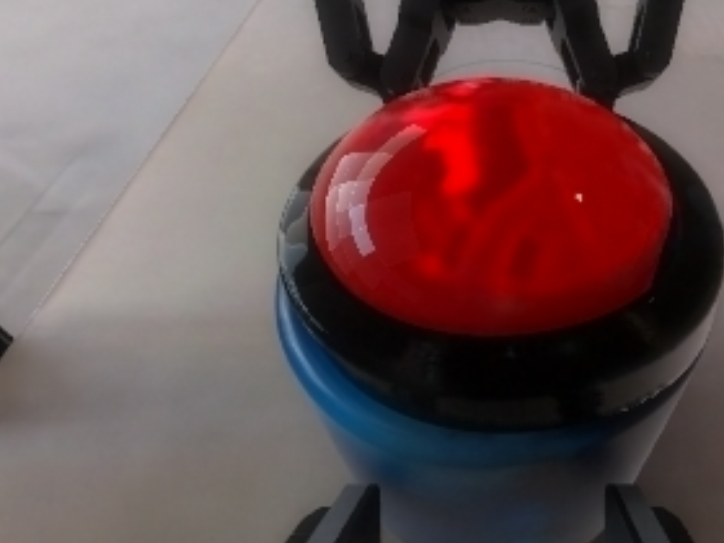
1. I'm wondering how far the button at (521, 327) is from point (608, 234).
0.024m
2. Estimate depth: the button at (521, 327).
0.094m
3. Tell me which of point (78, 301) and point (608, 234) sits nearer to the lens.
Point (608, 234)
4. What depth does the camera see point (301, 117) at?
0.353m
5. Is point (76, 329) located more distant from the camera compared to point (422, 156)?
Yep
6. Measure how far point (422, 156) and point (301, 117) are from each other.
0.259m
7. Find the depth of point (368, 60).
0.199m
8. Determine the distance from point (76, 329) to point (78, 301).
0.016m
